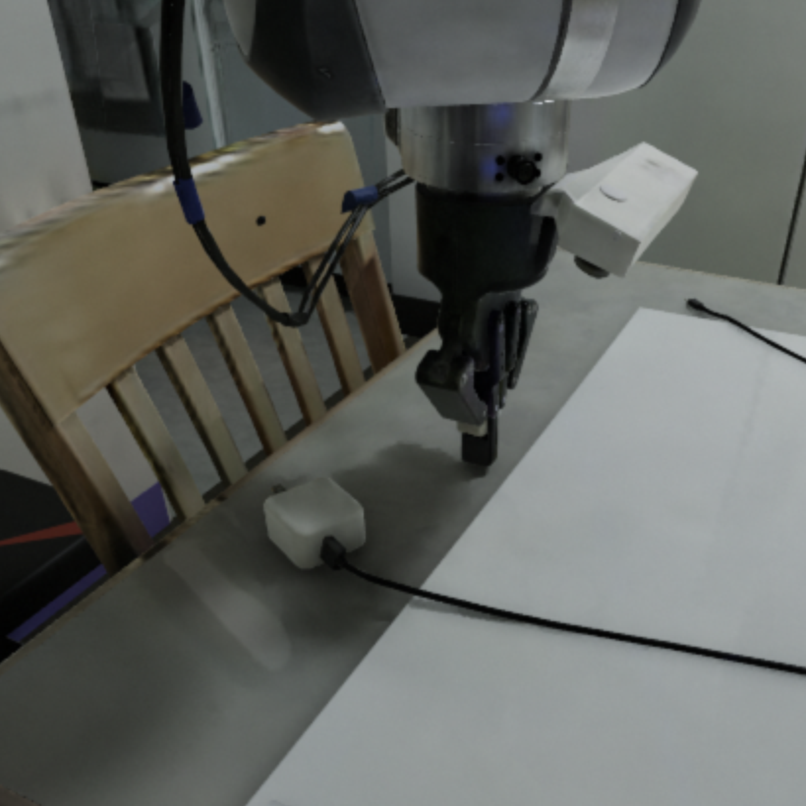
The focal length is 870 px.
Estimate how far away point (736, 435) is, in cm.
60.6
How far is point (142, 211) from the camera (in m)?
0.61
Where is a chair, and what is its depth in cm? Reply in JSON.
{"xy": [103, 274], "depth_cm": 57.1}
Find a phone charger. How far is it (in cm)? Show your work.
Pixel: (313, 502)
Opposite edges: (267, 530), (363, 515)
Apparent size = √((363 − 267)² + (530 − 515)²) = 97 px
Actual size ≈ 5.7 cm
Distance = focal length × actual size ÷ apparent size = 870 × 5.7 ÷ 97 = 51.1 cm
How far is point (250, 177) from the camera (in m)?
0.70
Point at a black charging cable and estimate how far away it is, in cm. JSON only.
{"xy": [663, 643], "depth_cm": 43.2}
